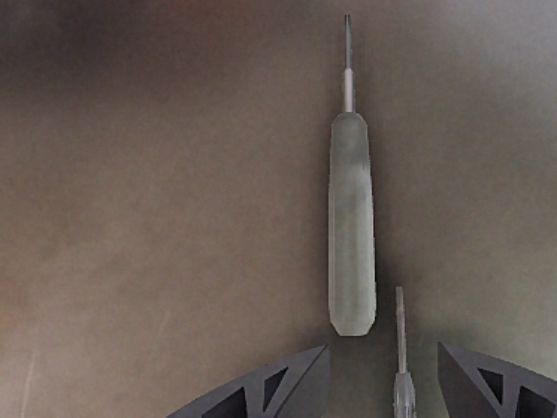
Prompt: Is point 496,217 out past 0.092 m from the camera? Write 1 for yes and 0 for no.
Response: 1

Prompt: Is the grey screwdriver @ 345,197 out past 0.062 m from the camera? Write 1 for yes and 0 for no.
Response: 1

Prompt: Is point 138,108 out past 0.3 m from the camera? Write 1 for yes and 0 for no.
Response: 0

Prompt: Is point 5,99 out past 0.1 m from the camera? Write 1 for yes and 0 for no.
Response: 1

